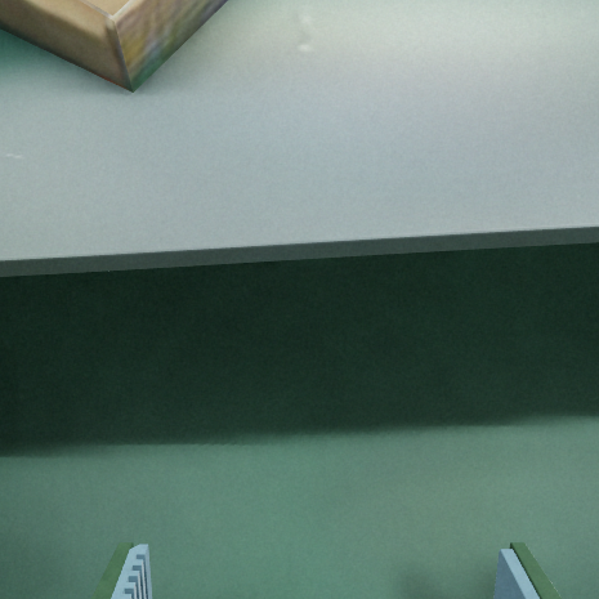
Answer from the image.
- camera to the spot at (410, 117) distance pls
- 20.2 inches
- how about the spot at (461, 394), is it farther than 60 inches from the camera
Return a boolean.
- false
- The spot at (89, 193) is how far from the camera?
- 19.2 inches
